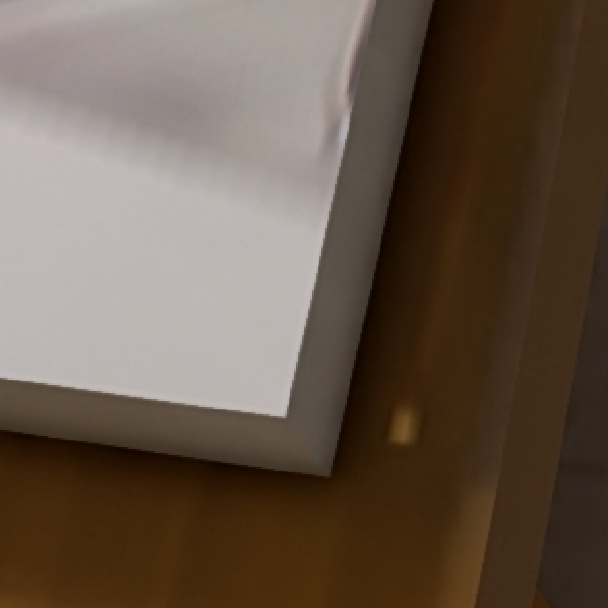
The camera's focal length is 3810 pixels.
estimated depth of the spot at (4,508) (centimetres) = 46.2
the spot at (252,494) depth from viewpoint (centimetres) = 45.4
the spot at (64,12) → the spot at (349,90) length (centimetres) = 3.9
